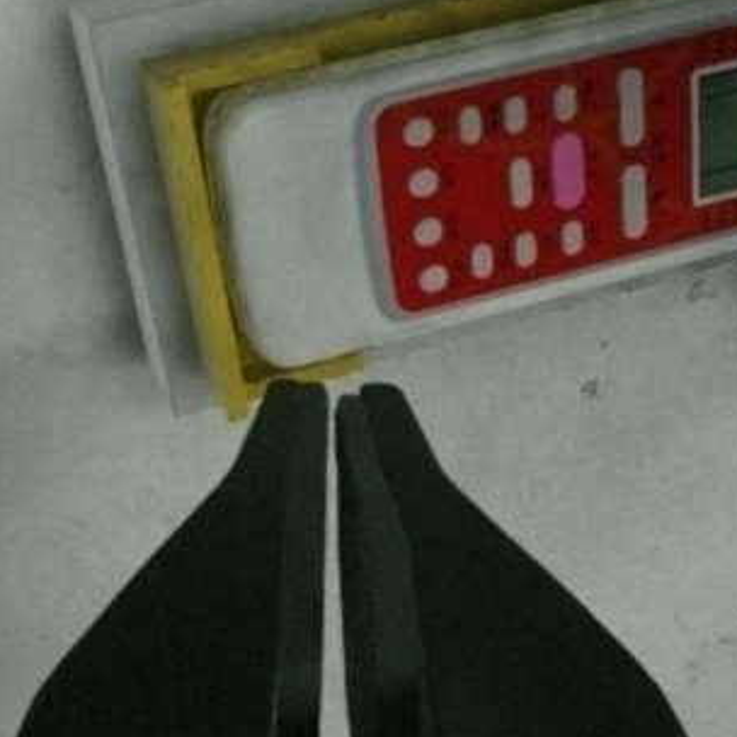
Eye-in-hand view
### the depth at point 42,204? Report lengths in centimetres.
27.4

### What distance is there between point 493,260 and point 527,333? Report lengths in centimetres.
7.9

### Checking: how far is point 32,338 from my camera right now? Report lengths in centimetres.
28.6

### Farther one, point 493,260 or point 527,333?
point 527,333

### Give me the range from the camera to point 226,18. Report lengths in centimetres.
24.0

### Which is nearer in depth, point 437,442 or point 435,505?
point 435,505

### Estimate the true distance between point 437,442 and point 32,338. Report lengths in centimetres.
10.7

